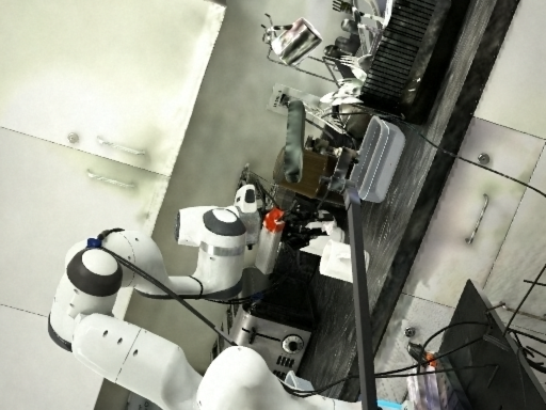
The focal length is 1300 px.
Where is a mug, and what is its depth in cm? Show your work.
Pixel: (291, 45)
Endpoints: (276, 54), (308, 22)
Size in pixels = √((308 - 276)² + (54 - 22)²) = 45 px
Real size ≈ 9.5 cm
Depth = focal length × real size / size in pixels = 1300 × 9.5 / 45 = 274.4 cm
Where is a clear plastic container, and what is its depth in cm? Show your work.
Pixel: (378, 171)
Endpoints: (363, 199), (390, 122)
Size in pixels = √((390 - 363)² + (199 - 122)²) = 82 px
Real size ≈ 17.9 cm
Depth = focal length × real size / size in pixels = 1300 × 17.9 / 82 = 283.8 cm
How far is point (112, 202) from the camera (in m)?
2.876
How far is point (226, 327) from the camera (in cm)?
320.8
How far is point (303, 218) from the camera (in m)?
2.864
